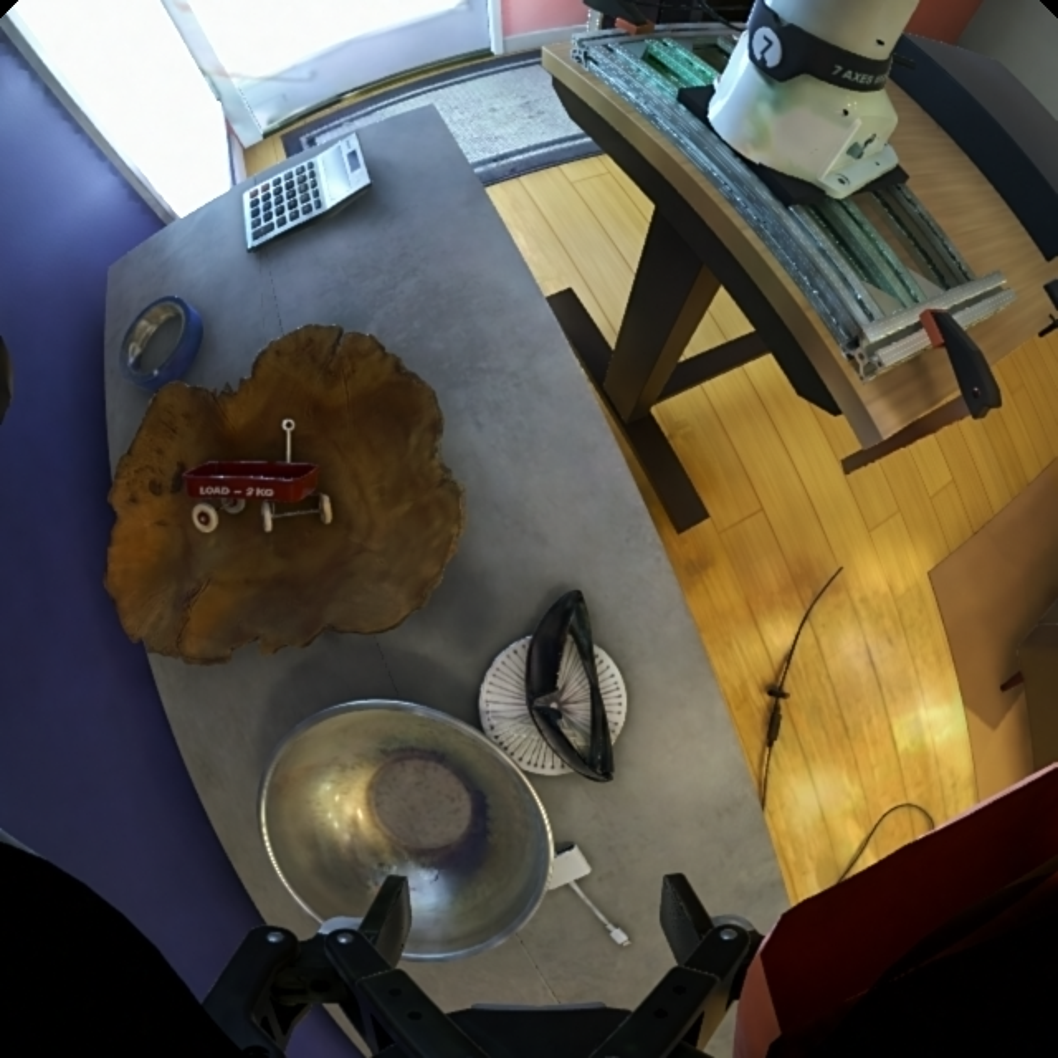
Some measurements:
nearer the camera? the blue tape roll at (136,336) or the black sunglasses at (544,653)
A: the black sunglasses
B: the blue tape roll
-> A
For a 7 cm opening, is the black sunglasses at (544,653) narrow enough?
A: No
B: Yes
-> B
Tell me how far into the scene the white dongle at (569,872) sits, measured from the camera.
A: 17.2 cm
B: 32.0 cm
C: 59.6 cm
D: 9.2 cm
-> B
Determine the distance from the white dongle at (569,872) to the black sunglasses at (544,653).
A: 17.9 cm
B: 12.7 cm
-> A
